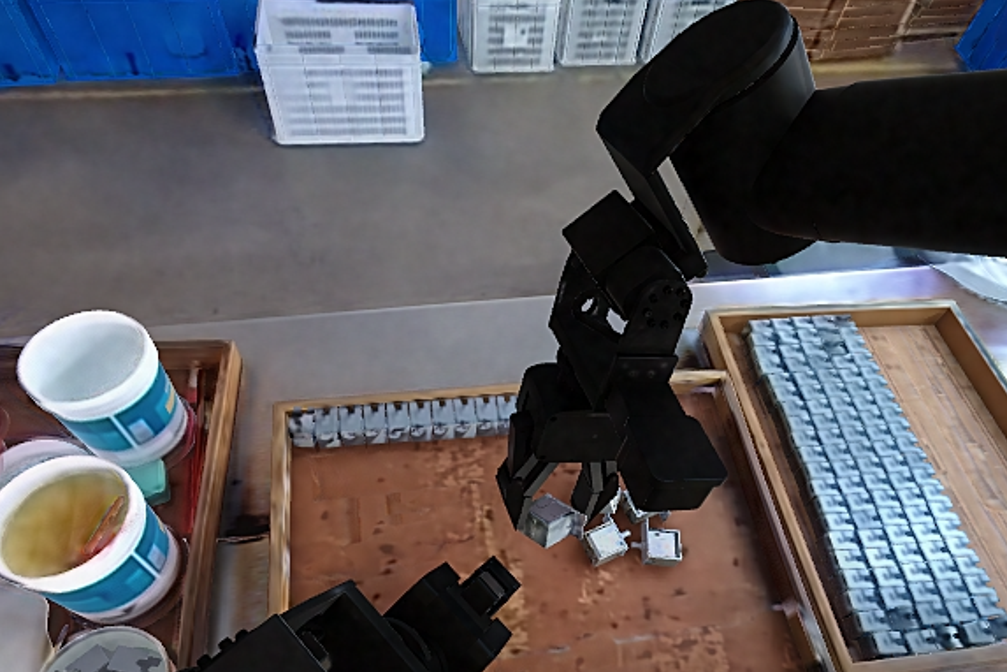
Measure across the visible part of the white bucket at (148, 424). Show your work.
True size ≈ 12.0 cm
Opposite edges: (72, 432), (156, 349)
Apparent size = √((156 - 72)² + (432 - 349)²) = 118 px
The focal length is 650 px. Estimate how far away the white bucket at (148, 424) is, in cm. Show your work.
Distance = focal length · true size / apparent size = 650 · 12.0 / 118 = 66.1 cm
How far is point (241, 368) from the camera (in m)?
0.84
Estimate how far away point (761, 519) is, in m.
0.66
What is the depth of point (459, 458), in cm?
68.8
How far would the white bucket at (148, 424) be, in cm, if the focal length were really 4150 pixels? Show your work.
Distance = focal length · true size / apparent size = 4150 · 12.0 / 118 = 422.0 cm
